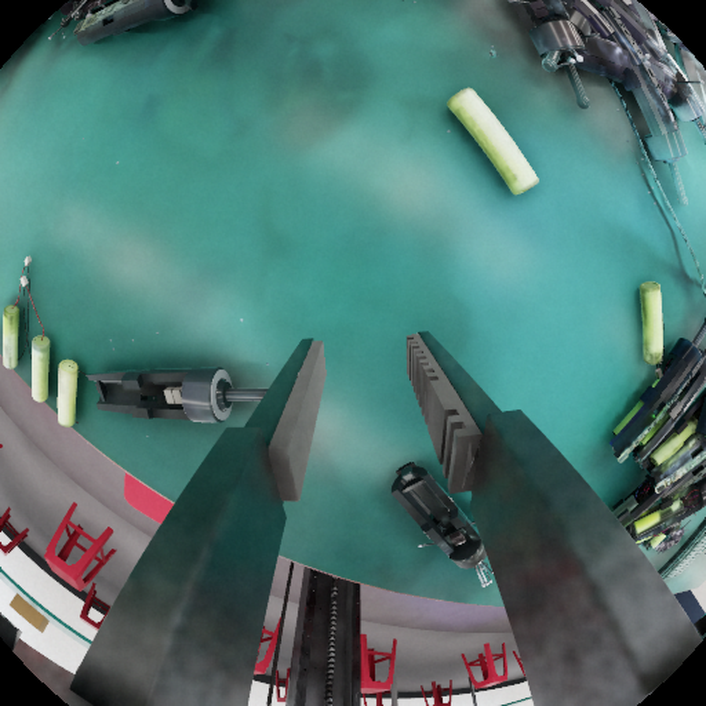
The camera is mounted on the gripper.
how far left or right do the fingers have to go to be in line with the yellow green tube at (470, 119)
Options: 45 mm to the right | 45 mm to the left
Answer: 45 mm to the right
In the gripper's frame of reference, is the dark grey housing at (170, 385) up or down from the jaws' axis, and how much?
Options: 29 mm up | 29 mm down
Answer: 29 mm down
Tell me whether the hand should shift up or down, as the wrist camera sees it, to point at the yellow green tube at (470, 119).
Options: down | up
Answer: up
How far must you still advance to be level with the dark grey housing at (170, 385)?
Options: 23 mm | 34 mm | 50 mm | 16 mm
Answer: 34 mm
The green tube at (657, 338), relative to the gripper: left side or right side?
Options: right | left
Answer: right
